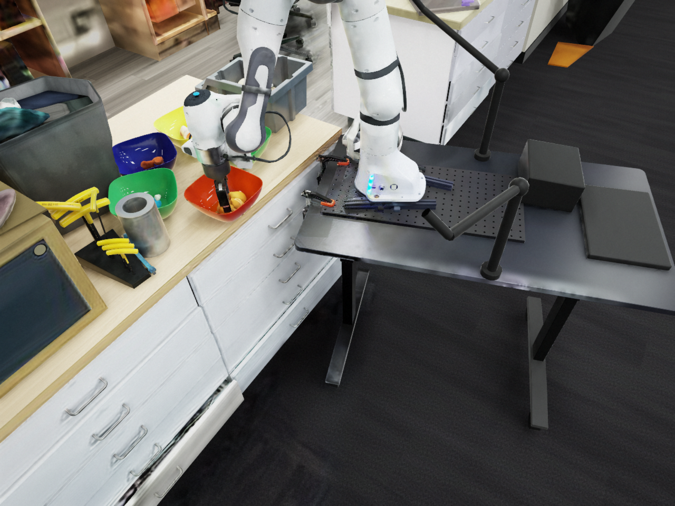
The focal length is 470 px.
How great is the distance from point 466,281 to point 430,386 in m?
0.619

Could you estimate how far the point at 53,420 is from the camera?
3.768ft

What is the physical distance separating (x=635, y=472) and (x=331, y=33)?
2.681m

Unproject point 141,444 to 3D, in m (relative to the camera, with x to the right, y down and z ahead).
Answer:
(-0.609, 0.594, 1.472)

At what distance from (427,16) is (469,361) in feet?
4.546

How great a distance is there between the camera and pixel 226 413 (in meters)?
1.781

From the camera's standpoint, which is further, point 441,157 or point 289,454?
point 289,454

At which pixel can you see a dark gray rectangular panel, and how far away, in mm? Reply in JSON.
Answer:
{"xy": [607, 230], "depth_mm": 1367}

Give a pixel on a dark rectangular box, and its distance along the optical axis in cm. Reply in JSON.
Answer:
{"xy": [553, 187], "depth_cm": 140.0}

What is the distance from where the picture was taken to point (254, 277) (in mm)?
1650

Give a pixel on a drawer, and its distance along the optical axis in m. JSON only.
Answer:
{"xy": [189, 370], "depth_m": 1.527}

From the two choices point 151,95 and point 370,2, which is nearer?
point 370,2

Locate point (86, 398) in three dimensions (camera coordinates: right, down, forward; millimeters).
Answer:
(-643, 373, 1212)

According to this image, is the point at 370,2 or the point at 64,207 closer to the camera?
the point at 370,2

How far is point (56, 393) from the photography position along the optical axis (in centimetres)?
112.2

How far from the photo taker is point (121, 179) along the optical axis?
1.461 meters

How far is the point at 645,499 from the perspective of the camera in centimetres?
168.6

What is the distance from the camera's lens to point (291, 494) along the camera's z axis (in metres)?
1.726

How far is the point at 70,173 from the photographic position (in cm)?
134.1

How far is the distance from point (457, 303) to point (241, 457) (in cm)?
118.8
